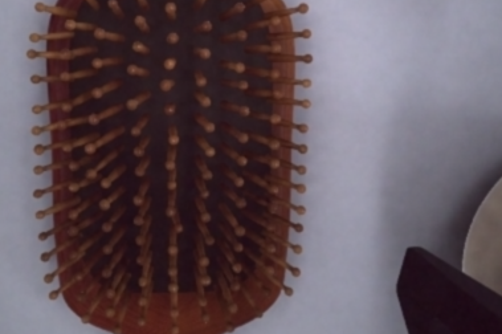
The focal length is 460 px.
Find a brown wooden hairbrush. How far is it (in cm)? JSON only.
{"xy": [156, 255], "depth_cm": 15.6}
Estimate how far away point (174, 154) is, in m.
0.137
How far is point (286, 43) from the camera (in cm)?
15.2
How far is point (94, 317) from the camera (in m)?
0.166
